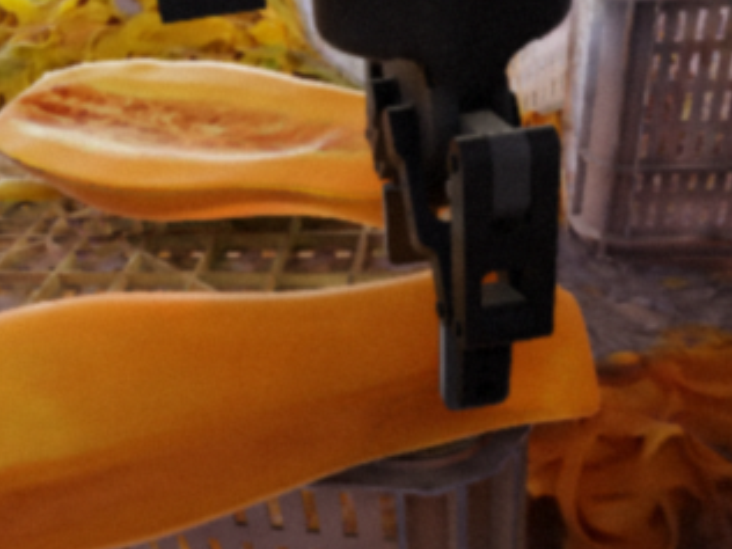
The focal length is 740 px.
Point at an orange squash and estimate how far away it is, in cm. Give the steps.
Location: (332, 383)
Opposite edges: (134, 291), (187, 528)
Span in pixels = √((187 - 134)² + (528 - 291)²) = 243 px
True span ≈ 8.5 cm
Distance from the camera = focal length · true span / span in pixels = 740 · 8.5 / 243 = 25.9 cm
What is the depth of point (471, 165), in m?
0.18
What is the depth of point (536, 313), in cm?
19.9
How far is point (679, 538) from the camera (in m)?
0.52
